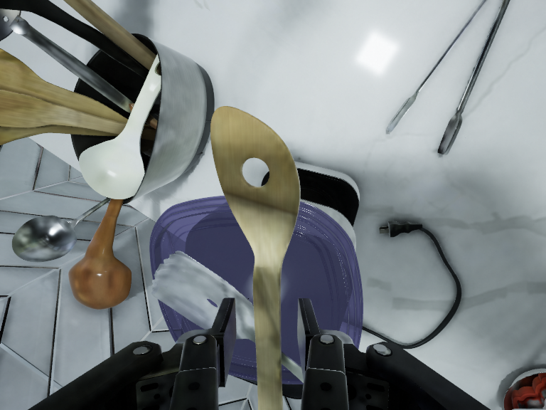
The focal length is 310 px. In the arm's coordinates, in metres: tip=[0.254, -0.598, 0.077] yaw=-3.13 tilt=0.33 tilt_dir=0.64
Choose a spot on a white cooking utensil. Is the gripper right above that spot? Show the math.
White cooking utensil: at (113, 178)
Where the gripper would land: (296, 249)
Offset right in the image: about -0.279 m
Offset up in the image: about 0.002 m
Image right, in the arm's axes = (cos(yaw), sin(yaw)) = (cos(-3.13), sin(-3.13)) = (-1.000, -0.012)
Image up, in the arm's axes = (-sin(yaw), cos(yaw)) = (0.012, -1.000)
Move = offset right * image right + offset up * image up = -0.279 * (-1.000, -0.012) + 0.002 * (0.012, -1.000) = (0.279, 0.001) m
Target = tip + move = (0.254, -0.598) + (0.279, 0.001) = (0.533, -0.597) m
Distance to move = sqrt(0.279^2 + 0.001^2) = 0.279 m
Lined up (within 0.02 m)? 0.279 >= 0.02, so no
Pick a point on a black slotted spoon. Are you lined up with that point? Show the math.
Black slotted spoon: at (53, 11)
Where the gripper would land: (296, 249)
Offset right in the image: about -0.227 m
Offset up in the image: about 0.176 m
Image right, in the arm's axes = (cos(yaw), sin(yaw)) = (cos(-3.13), sin(-3.13)) = (-1.000, -0.012)
Image up, in the arm's axes = (-sin(yaw), cos(yaw)) = (0.012, -1.000)
Move = offset right * image right + offset up * image up = -0.227 * (-1.000, -0.012) + 0.176 * (0.012, -1.000) = (0.229, -0.173) m
Target = tip + move = (0.254, -0.598) + (0.229, -0.173) = (0.483, -0.771) m
Distance to move = sqrt(0.229^2 + (-0.173)^2) = 0.287 m
Lined up (within 0.02 m)? 0.287 >= 0.02, so no
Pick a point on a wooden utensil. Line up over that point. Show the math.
Wooden utensil: at (6, 137)
Where the gripper would land: (296, 249)
Offset right in the image: about -0.322 m
Offset up in the image: about 0.066 m
Image right, in the arm's axes = (cos(yaw), sin(yaw)) = (cos(-3.13), sin(-3.13)) = (-1.000, -0.012)
Image up, in the arm's axes = (-sin(yaw), cos(yaw)) = (0.012, -1.000)
Move = offset right * image right + offset up * image up = -0.322 * (-1.000, -0.012) + 0.066 * (0.012, -1.000) = (0.323, -0.062) m
Target = tip + move = (0.254, -0.598) + (0.323, -0.062) = (0.577, -0.660) m
Distance to move = sqrt(0.323^2 + (-0.062)^2) = 0.329 m
Lined up already (within 0.02 m)? 0.329 >= 0.02, so no
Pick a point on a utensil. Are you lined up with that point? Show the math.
Utensil: at (89, 11)
Where the gripper would land: (296, 249)
Offset right in the image: about -0.217 m
Offset up in the image: about 0.182 m
Image right, in the arm's axes = (cos(yaw), sin(yaw)) = (cos(-3.13), sin(-3.13)) = (-1.000, -0.012)
Image up, in the arm's axes = (-sin(yaw), cos(yaw)) = (0.012, -1.000)
Move = offset right * image right + offset up * image up = -0.217 * (-1.000, -0.012) + 0.182 * (0.012, -1.000) = (0.219, -0.179) m
Target = tip + move = (0.254, -0.598) + (0.219, -0.179) = (0.473, -0.777) m
Distance to move = sqrt(0.219^2 + (-0.179)^2) = 0.283 m
Lined up (within 0.02 m)? 0.283 >= 0.02, so no
